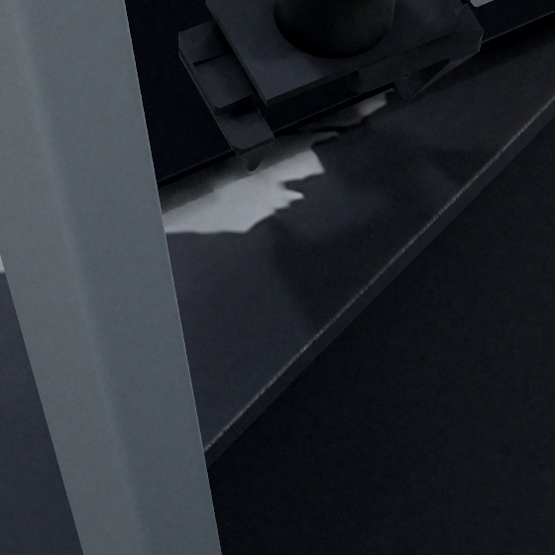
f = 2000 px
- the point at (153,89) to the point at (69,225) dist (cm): 64.5
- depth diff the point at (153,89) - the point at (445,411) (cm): -17.3
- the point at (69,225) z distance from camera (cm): 44.5
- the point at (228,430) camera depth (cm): 96.2
